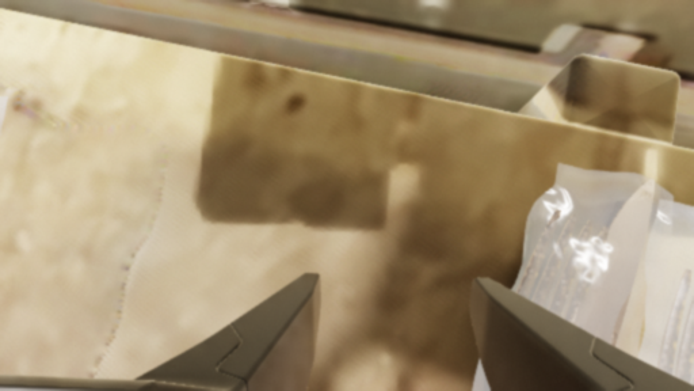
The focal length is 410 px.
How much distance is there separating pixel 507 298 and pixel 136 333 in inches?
4.86

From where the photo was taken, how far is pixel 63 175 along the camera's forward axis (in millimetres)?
154

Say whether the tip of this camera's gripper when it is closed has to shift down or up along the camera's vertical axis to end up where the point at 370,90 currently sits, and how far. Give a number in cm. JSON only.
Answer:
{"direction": "up", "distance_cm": 6.5}

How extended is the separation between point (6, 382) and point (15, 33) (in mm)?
183

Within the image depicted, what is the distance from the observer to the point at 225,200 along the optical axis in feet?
0.492

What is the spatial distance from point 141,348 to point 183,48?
0.111m

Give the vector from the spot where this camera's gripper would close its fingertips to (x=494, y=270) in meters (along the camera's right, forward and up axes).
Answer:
(0.038, 0.032, 0.000)

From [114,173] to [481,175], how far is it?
13.4 centimetres

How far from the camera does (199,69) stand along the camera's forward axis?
15.8 cm

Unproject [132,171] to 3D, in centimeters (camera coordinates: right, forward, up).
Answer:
(-7.9, 15.3, 0.9)

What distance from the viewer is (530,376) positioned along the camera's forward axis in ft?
0.246

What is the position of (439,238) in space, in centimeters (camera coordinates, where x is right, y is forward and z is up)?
(3.2, 14.4, -1.5)

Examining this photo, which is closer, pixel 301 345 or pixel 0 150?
pixel 301 345

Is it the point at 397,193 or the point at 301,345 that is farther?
the point at 397,193

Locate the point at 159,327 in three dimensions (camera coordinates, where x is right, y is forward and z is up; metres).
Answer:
(-0.065, 0.144, -0.046)

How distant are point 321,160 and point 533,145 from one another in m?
0.076

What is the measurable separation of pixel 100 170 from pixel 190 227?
1.62 inches

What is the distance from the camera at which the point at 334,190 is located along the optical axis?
0.148 m

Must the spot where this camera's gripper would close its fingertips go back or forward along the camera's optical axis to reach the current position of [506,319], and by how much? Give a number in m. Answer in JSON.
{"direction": "back", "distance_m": 0.025}

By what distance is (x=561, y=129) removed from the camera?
14.8cm

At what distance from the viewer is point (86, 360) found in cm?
14.3

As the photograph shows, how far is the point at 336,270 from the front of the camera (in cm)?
14.4

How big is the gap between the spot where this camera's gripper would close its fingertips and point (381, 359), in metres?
0.041

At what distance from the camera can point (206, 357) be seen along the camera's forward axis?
6.3cm
